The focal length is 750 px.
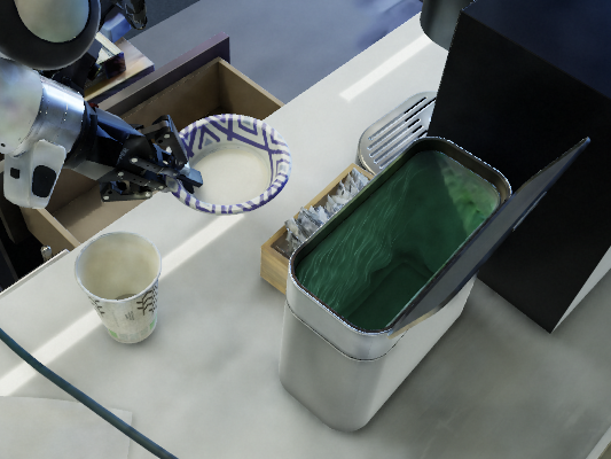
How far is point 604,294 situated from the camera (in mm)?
923

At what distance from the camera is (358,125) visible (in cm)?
107.0

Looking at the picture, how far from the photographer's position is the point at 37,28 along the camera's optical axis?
0.601m

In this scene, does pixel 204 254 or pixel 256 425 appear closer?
pixel 256 425

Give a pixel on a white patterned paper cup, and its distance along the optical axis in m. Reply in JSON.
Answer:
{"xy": [103, 275], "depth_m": 0.824}

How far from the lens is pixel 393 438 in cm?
79.4

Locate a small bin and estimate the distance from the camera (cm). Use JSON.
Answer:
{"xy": [316, 376], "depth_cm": 73.6}

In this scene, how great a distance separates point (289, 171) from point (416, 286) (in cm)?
20.4

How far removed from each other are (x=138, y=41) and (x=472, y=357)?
1921 millimetres

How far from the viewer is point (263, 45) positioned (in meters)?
2.481

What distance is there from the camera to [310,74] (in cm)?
241.1

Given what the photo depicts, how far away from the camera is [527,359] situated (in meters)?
0.862

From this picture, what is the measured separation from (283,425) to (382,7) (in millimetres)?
2117

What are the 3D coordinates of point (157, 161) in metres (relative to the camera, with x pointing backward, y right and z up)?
(-0.830, -0.166, 0.076)

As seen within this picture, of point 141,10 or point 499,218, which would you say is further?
point 499,218

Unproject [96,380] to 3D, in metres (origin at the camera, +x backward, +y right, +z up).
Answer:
(-0.810, -0.229, -0.165)

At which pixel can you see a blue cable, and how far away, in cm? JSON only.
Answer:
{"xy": [20, 351], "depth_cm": 76.4}

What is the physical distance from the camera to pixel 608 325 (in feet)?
2.942

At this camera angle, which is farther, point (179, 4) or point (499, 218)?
point (179, 4)

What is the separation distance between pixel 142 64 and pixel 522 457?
0.855 m
